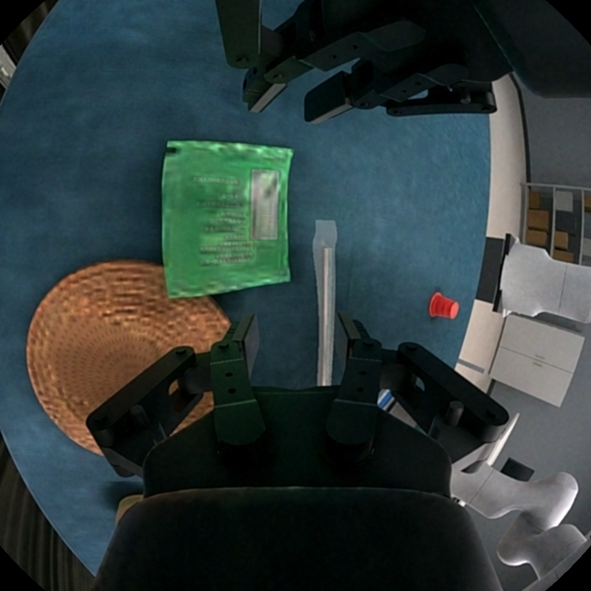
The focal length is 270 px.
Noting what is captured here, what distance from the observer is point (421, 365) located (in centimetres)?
9.2

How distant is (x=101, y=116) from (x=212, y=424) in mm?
176

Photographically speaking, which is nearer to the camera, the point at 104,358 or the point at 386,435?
the point at 386,435

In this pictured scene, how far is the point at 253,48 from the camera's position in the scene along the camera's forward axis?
63 mm

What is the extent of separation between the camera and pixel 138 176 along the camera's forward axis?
12.8 cm

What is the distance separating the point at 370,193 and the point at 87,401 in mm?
274

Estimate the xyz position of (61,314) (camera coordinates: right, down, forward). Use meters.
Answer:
(-0.139, 0.011, 0.115)

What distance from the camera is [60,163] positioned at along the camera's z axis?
10.0cm

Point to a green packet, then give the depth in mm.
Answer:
(223, 231), 157 mm

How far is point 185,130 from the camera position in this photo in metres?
0.14

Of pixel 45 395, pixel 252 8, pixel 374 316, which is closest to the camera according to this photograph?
pixel 252 8

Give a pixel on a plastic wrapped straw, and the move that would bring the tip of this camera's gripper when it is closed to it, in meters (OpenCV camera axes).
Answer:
(324,234), offset (0.021, -0.067, 0.047)

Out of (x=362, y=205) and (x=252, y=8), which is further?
(x=362, y=205)

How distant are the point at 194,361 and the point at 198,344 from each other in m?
0.06

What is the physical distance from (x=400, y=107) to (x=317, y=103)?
0.05 meters

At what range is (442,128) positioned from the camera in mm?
257

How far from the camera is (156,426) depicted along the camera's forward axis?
0.237 feet

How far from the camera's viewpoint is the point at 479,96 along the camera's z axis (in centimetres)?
7.8

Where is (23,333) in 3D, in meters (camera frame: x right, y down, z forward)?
(-0.174, 0.024, 0.105)

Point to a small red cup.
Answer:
(435, 304)
